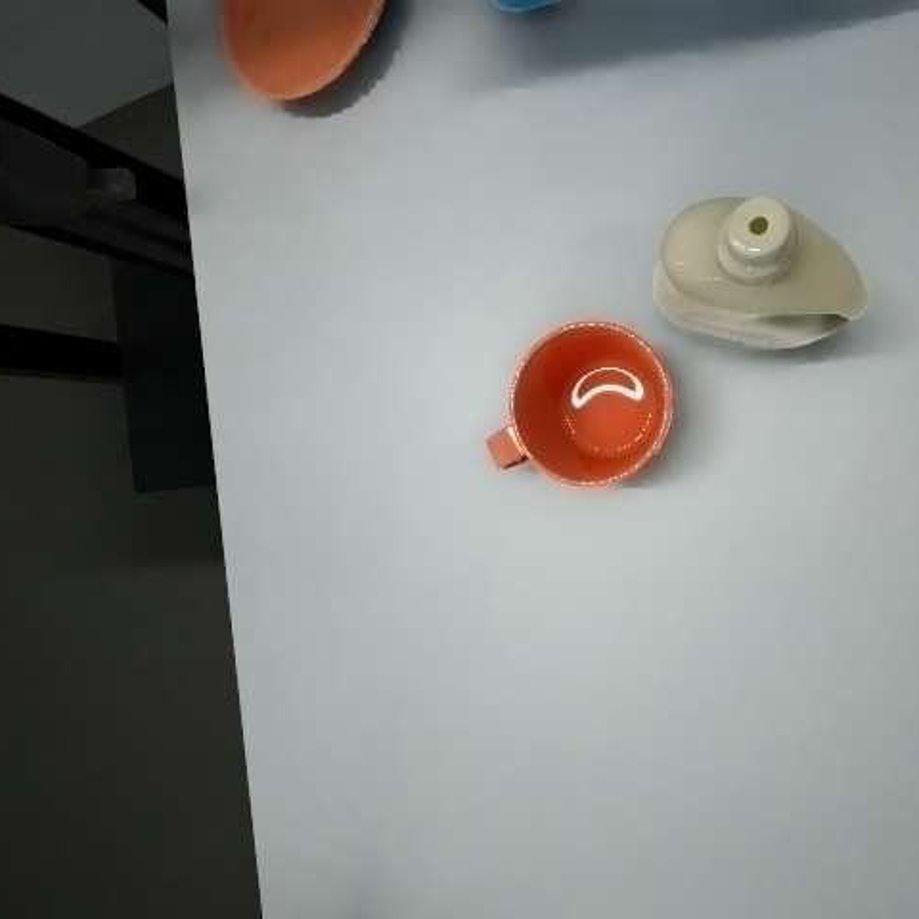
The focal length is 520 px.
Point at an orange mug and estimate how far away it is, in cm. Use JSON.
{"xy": [602, 410], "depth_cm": 22.1}
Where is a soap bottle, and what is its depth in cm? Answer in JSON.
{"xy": [692, 268], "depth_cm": 13.7}
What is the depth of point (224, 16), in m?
0.265
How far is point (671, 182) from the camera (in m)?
0.210
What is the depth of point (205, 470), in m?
0.931
